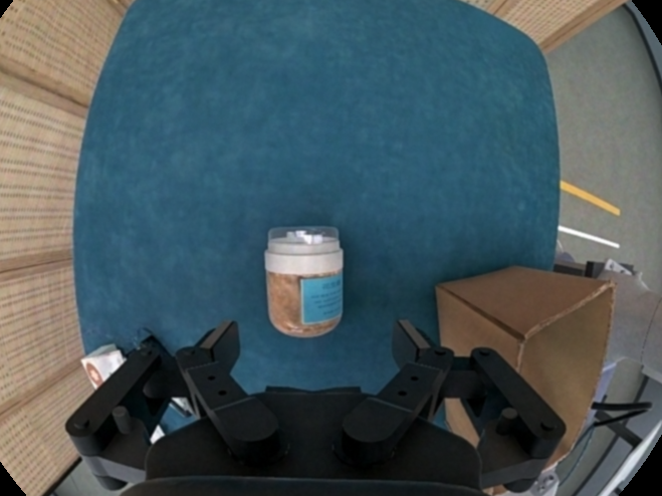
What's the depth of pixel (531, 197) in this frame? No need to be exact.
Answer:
0.29 m
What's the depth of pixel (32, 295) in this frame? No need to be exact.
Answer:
0.49 m
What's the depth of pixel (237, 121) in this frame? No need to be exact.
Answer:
0.27 m
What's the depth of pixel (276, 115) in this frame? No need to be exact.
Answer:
0.27 m
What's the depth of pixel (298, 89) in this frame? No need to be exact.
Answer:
0.27 m
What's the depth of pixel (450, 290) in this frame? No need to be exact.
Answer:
0.26 m
